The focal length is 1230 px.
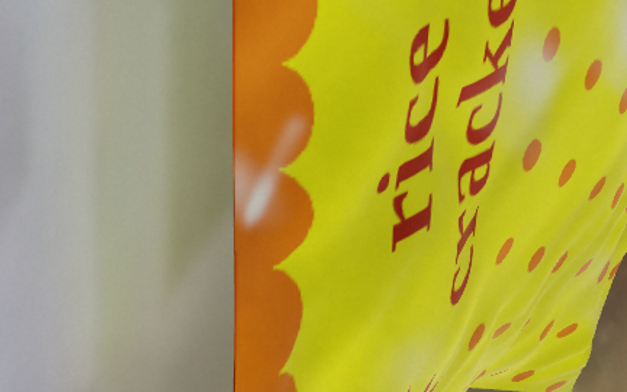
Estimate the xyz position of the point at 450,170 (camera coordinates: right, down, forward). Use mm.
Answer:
(16, -3, 143)

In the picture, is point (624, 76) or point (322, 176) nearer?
point (322, 176)

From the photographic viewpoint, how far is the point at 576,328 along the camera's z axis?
9.13 inches

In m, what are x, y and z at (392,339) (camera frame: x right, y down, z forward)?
(0.009, 0.016, 0.140)

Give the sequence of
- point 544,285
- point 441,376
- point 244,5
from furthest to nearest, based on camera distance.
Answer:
point 544,285 → point 441,376 → point 244,5

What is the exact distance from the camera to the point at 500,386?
24.4cm

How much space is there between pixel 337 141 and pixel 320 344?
0.076ft

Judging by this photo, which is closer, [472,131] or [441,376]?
[472,131]

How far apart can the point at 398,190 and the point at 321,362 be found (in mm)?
20

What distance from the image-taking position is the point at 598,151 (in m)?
0.175

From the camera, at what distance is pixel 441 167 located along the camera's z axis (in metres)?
0.140

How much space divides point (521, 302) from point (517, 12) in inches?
2.19

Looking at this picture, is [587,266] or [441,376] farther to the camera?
[587,266]

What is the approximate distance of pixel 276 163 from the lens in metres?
0.121

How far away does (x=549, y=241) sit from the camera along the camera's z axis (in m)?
0.178

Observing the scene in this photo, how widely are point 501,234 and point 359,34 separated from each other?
0.049 meters

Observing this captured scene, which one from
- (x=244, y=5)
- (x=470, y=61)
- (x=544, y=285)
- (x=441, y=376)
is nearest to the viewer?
(x=244, y=5)

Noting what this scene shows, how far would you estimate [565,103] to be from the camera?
0.526 ft

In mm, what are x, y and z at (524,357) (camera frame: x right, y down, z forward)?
(37, 29, 218)

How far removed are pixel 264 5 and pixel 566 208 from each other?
0.077 metres

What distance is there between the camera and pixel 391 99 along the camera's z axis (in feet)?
0.413

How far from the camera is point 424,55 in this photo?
130 mm
